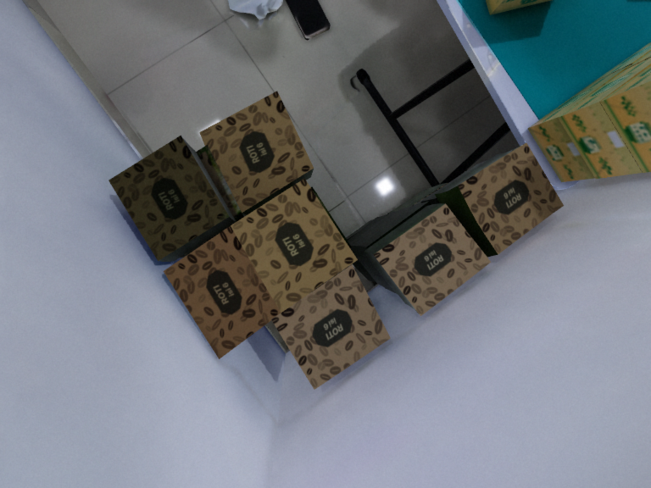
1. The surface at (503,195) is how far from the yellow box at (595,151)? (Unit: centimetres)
15.9 cm
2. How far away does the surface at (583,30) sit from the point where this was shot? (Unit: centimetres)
56.2 cm
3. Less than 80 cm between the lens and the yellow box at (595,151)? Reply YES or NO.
YES
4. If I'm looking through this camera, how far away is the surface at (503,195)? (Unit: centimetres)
46.8 cm
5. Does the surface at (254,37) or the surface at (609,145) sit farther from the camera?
the surface at (254,37)
